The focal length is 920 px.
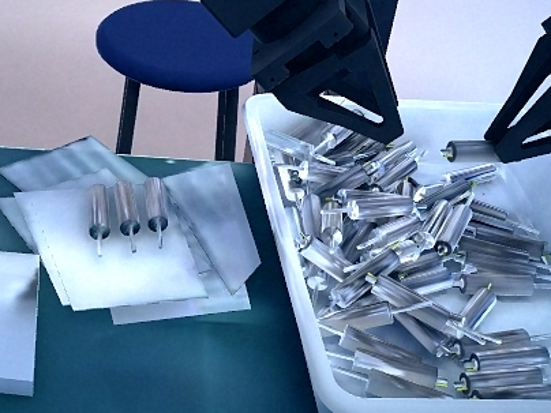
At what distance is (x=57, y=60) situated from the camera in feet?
7.87

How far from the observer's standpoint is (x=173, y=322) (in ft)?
2.00

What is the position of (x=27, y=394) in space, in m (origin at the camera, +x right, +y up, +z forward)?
(-0.145, -0.110, 0.540)

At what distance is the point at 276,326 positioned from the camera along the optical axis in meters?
0.62

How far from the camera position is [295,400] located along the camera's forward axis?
57.3cm

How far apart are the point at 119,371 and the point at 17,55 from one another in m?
1.98

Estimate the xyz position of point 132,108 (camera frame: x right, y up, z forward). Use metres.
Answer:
(-0.250, 0.171, 1.590)

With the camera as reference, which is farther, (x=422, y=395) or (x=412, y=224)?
(x=412, y=224)

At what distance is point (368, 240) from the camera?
2.118ft

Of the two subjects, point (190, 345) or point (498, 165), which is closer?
point (190, 345)

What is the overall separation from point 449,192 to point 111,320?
0.29 m

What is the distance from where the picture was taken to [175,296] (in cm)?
61.0

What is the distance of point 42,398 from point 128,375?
0.05 m

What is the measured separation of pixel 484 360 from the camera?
0.60 metres

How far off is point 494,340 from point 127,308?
0.24m

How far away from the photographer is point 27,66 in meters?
2.35

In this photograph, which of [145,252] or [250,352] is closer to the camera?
[250,352]

